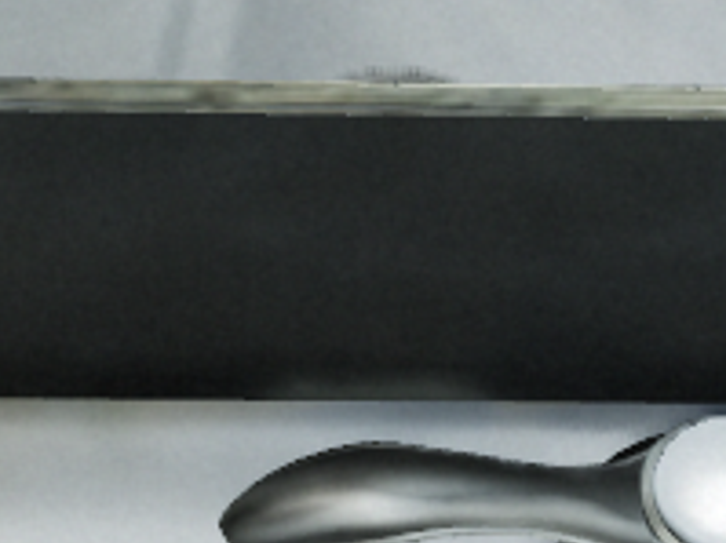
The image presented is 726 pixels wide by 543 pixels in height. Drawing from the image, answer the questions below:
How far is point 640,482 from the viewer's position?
26.0cm

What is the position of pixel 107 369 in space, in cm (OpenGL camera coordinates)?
(-5.6, -2.2, -34.2)

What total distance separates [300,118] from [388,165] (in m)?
0.02

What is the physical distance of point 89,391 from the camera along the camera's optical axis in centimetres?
35.0

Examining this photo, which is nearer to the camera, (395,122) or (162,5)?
(162,5)

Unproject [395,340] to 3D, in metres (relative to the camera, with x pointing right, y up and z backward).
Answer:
(0.007, -0.015, -0.324)

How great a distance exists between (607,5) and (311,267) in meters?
0.10

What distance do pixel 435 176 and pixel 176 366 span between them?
0.291ft

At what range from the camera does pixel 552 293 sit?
0.31m

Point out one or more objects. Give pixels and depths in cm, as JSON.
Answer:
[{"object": "faucet handle", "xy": [676, 519], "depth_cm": 25.1}]

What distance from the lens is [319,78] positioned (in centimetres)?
23.7

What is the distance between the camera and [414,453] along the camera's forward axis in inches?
9.93

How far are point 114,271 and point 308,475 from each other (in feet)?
0.27

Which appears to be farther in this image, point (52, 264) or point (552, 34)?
point (52, 264)

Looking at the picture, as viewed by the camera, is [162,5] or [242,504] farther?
[242,504]

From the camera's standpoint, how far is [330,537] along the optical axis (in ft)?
0.81

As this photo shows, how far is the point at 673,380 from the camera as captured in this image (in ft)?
1.08

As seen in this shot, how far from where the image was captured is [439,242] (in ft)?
0.97
